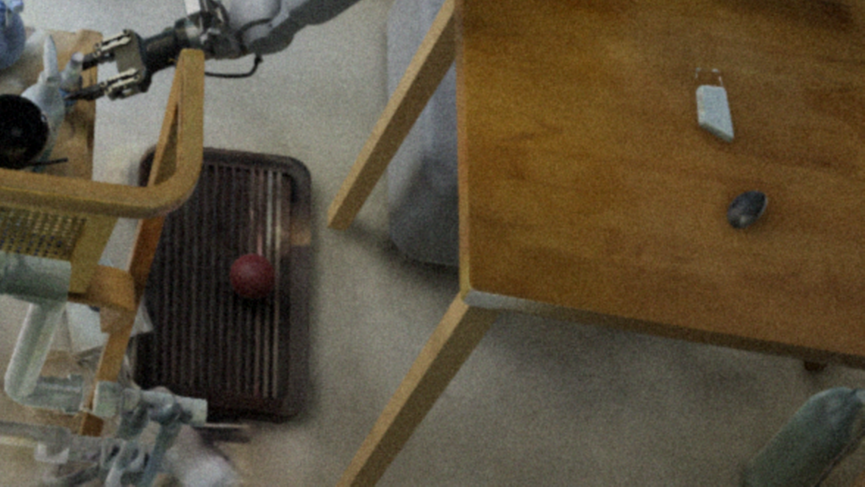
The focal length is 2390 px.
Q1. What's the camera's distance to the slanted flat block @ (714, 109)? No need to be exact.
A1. Roughly 3.2 m from the viewpoint.

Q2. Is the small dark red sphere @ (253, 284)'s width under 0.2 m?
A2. Yes.

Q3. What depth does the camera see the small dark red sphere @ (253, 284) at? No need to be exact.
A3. It's 3.7 m away.

